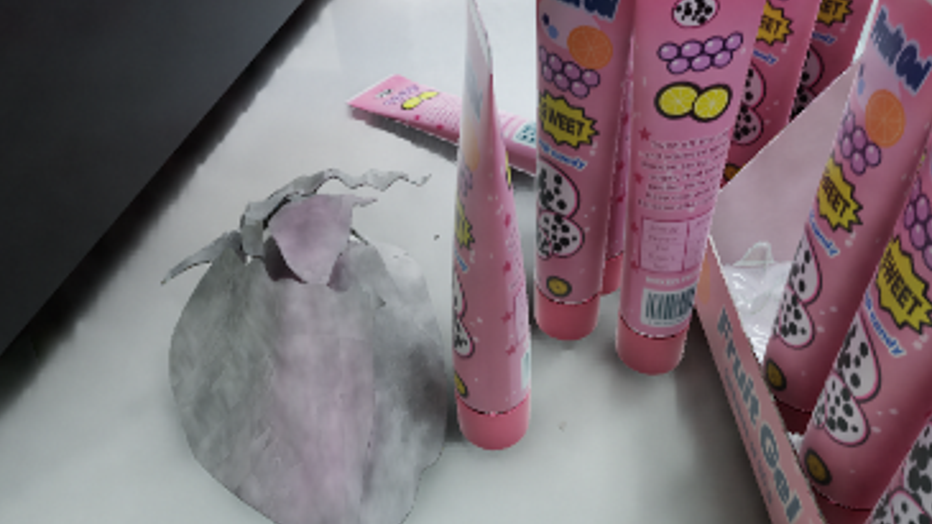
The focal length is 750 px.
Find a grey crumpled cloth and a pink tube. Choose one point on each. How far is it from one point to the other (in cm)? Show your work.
Grey crumpled cloth: at (310, 315), depth: about 23.6 cm
Pink tube: at (486, 397), depth: about 23.3 cm
Gap across the image: about 6.0 cm
Depth gap = 23.6 - 23.3 = 0.3 cm
Straight-line distance = sqrt(gap across the image^2 + depth gap^2) = sqrt(6.0^2 + 0.3^2) = 6.0 cm
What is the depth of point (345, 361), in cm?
23.8
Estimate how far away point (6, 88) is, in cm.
24.1
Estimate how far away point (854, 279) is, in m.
0.19
